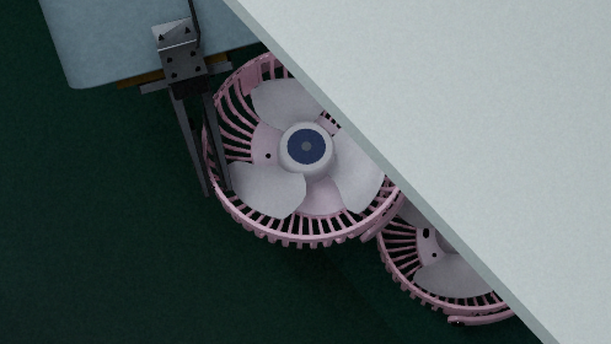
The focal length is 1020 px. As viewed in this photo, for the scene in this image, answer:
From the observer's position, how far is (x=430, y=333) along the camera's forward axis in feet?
2.96

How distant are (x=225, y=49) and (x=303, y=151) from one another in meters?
0.11

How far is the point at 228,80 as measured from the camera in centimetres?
77.0

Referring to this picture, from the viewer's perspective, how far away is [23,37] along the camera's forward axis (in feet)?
3.30

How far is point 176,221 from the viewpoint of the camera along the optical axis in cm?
93.7

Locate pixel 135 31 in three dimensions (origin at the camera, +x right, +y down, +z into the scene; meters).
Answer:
(-0.112, -0.093, 0.674)

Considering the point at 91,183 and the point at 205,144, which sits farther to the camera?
the point at 91,183

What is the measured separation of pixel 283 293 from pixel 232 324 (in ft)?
0.17

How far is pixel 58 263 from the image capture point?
0.92 meters

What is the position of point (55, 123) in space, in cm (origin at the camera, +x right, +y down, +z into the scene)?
(-23.8, -4.6, 97.2)

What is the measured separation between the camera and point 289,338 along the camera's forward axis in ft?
2.94

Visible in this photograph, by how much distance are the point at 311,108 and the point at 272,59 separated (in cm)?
4.9

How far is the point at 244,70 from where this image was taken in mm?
777

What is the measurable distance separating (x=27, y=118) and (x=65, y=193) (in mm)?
88

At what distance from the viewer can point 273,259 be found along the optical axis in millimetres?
925

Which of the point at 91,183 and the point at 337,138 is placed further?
the point at 91,183
